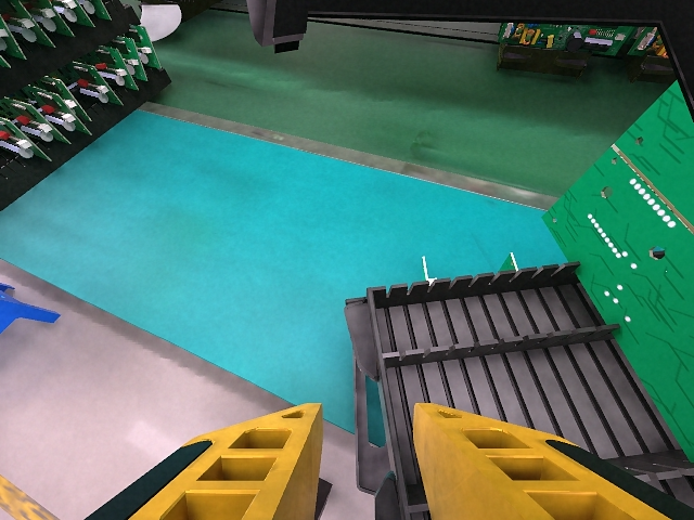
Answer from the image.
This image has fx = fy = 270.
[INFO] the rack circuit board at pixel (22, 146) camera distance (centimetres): 35.2
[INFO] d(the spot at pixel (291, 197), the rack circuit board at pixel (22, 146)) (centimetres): 35.5
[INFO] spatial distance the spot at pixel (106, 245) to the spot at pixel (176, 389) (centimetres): 77.0
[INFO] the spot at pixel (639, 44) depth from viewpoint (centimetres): 45.1
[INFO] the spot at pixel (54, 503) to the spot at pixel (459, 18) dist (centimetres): 131.8
